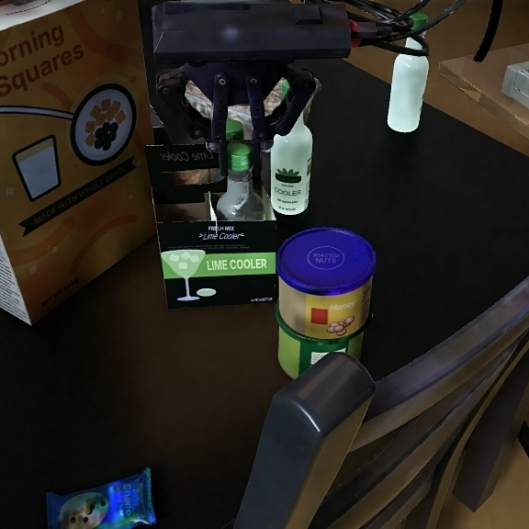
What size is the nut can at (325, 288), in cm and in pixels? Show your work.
True span ≈ 10.3 cm
Endpoints: (325, 227), (325, 338)
Span in pixels = 338 − 227 = 111 px
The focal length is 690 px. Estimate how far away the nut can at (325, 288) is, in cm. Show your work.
Distance from the camera = focal length × true span ÷ span in pixels = 690 × 10.3 ÷ 111 = 64.0 cm
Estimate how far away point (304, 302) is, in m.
0.594
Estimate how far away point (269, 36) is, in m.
0.467
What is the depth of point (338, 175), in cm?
92.7
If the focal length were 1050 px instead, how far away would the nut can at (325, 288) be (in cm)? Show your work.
Distance from the camera = focal length × true span ÷ span in pixels = 1050 × 10.3 ÷ 111 = 97.4 cm
